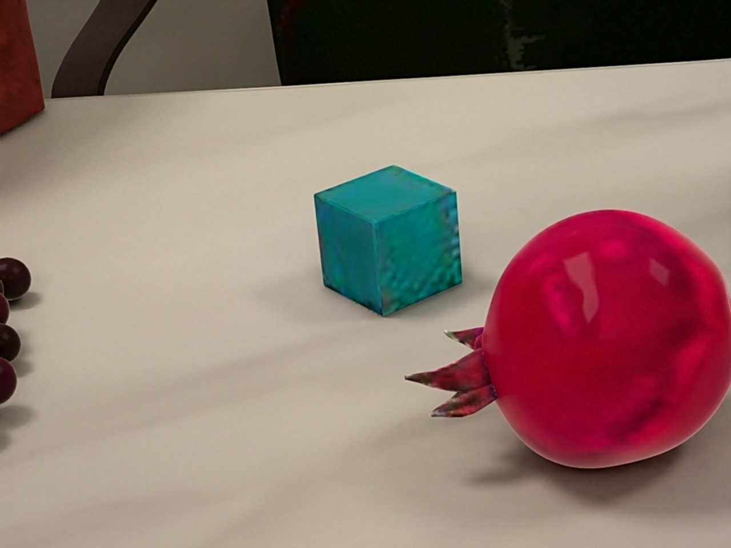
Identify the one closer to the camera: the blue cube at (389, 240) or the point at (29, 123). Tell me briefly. The blue cube at (389, 240) is closer.
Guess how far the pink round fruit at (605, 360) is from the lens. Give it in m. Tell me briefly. Its depth is about 0.547 m.
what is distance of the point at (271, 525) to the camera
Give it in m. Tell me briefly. 0.577 m from the camera.
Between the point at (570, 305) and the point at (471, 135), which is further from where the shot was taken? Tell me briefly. I think the point at (471, 135).
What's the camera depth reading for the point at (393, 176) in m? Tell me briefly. About 0.724 m from the camera.
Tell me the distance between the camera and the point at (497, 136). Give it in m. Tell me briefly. Looks like 0.862 m.
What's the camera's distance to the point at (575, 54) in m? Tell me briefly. It's 1.484 m away.
